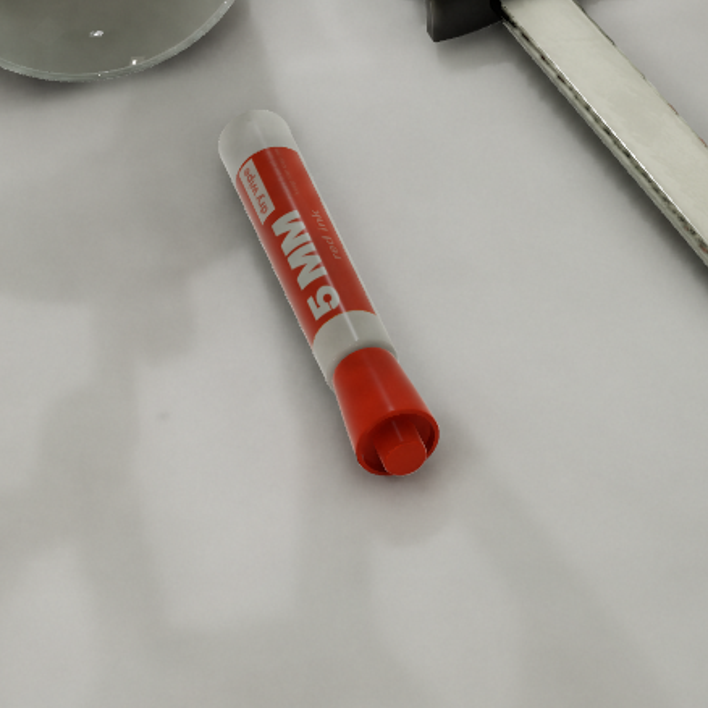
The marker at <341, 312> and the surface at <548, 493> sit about 6.1 cm from each other.
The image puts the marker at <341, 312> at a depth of 47.7 cm.
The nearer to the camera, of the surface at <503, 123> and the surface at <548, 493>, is the surface at <548, 493>.
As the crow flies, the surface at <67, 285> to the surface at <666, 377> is 14.4 cm.
